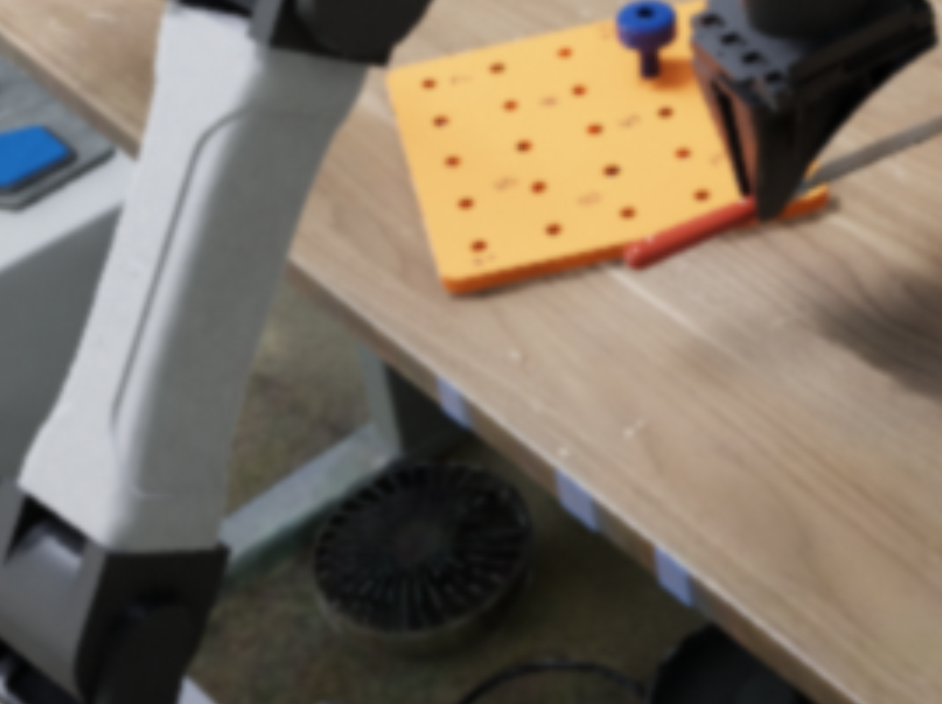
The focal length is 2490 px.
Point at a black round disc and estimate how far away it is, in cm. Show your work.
Location: (383, 548)
Endpoints: (325, 612), (528, 511)
Span in the image = √((528 - 325)² + (612 - 511)²) = 227 px
True span ≈ 20.3 cm
Distance from the camera = focal length · true span / span in the image = 2490 · 20.3 / 227 = 222.7 cm
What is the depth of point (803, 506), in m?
1.108
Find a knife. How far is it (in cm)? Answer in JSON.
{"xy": [838, 166], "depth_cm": 120.8}
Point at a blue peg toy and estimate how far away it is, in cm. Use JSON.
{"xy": [646, 26], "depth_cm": 135.2}
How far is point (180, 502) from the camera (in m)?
0.918
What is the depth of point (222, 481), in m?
0.935
